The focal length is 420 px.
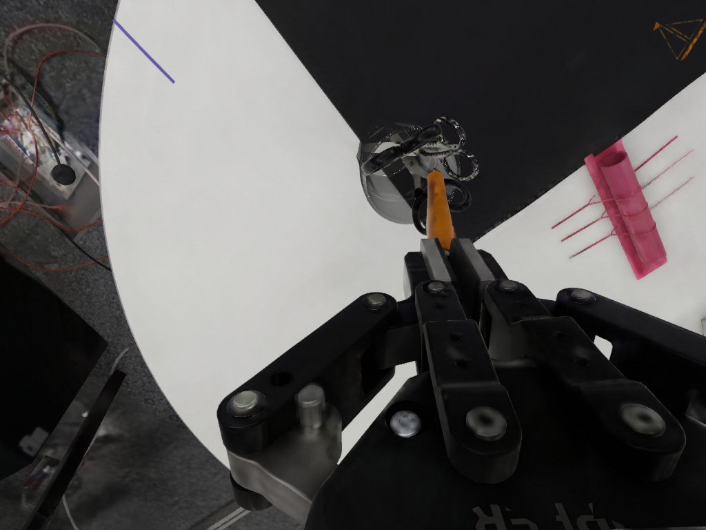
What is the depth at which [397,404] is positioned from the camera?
8.6 cm

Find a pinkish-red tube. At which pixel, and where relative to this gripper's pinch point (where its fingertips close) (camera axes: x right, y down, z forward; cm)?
(602, 168), offset (24.0, -10.4, 29.9)

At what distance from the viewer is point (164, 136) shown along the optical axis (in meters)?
0.408

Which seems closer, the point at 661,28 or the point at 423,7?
the point at 423,7

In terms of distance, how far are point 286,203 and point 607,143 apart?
359mm

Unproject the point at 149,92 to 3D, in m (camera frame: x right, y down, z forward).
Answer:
(-0.187, -0.159, 0.390)

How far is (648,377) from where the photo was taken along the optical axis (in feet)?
0.338

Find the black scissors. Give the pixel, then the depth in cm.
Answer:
[409,161], 37.4 cm

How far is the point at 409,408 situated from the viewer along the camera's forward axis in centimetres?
8.5

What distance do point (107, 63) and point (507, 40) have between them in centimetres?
36.9

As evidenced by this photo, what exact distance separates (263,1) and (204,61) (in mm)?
74

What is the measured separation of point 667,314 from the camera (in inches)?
23.34

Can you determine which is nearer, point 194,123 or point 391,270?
point 194,123

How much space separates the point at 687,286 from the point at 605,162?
0.242m

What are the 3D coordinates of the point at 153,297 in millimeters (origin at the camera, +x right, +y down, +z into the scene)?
(-224, 36, 477)

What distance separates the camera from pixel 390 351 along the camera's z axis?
0.120 metres

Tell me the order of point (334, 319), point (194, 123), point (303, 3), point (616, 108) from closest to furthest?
point (334, 319), point (303, 3), point (194, 123), point (616, 108)

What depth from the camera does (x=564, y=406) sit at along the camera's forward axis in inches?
3.30

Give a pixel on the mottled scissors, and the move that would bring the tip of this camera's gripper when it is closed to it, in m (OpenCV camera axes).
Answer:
(440, 141), offset (0.030, -0.090, 0.149)

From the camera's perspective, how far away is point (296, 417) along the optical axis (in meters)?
0.090
